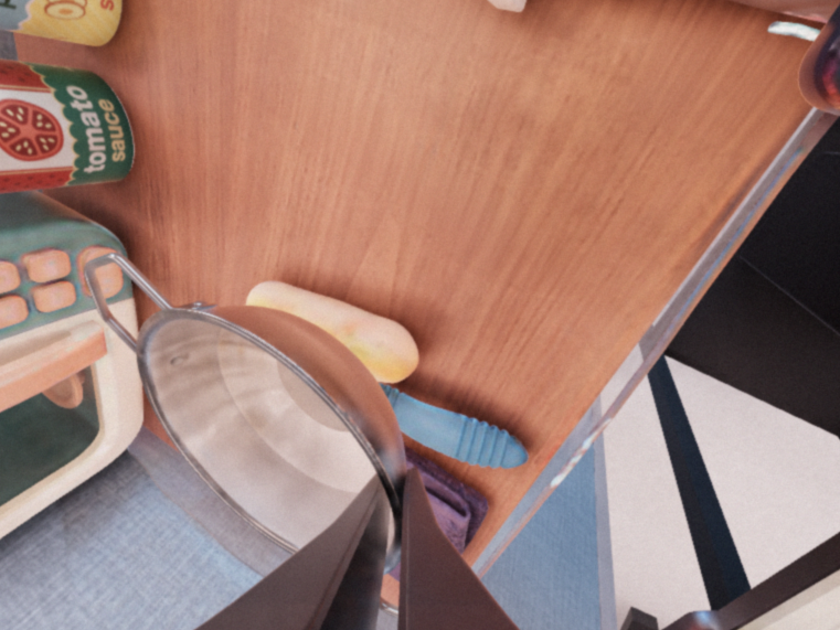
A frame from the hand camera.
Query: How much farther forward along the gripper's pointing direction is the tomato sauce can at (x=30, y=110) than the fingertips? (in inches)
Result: 4.8
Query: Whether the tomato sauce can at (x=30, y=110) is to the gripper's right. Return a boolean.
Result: False
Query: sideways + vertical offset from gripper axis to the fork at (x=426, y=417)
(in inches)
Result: right by 0.3 / down by 1.6
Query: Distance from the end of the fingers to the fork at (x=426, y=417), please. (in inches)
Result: 2.8
